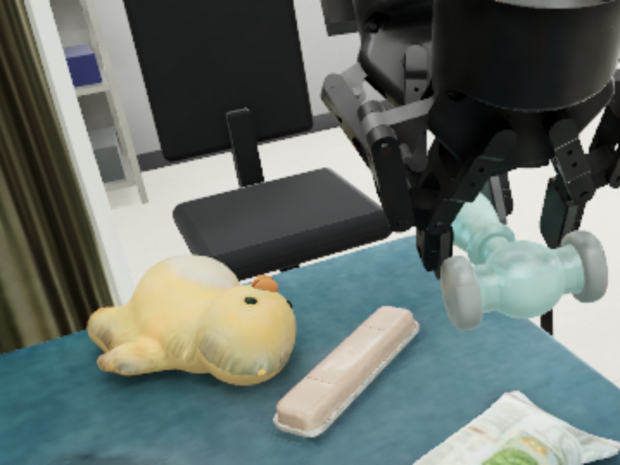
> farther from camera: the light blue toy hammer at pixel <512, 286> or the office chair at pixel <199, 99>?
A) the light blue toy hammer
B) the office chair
B)
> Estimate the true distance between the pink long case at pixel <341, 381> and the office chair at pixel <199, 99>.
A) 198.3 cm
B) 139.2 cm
B)
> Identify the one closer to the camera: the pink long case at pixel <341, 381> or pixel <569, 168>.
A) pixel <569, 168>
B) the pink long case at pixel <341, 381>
A)
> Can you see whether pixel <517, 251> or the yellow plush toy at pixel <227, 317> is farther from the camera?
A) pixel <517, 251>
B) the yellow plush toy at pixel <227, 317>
B)
